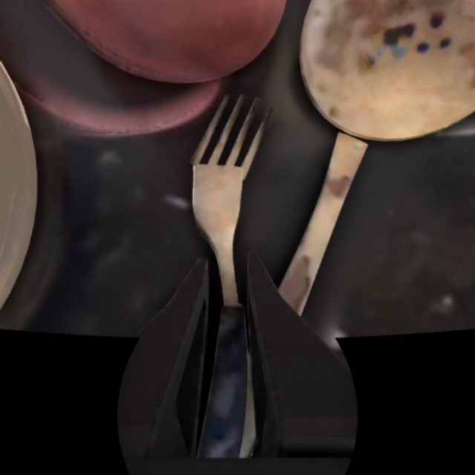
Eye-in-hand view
Operator: Compute the lateral displacement of the fork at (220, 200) from the center of the fingertips. [mm]
Robot: Left 4 mm
Operator: Could you tell me how far to the left or right the point at (194, 32) is from the fingers, in mm?
Robot: Left 10 mm
Operator: Give the horizontal offset in the image from the fingertips to the point at (396, 1).
[1] right 69 mm
[2] left 69 mm
Robot: 1
Operator: how far to the point at (98, 35) from the fingertips
[1] 90 mm
[2] 24 mm
[3] 47 mm
Robot: 1
Operator: Is the gripper going to be short of the point at (396, 1) even after moving 100 mm in the direction it points?
[1] Yes
[2] No
Robot: 2
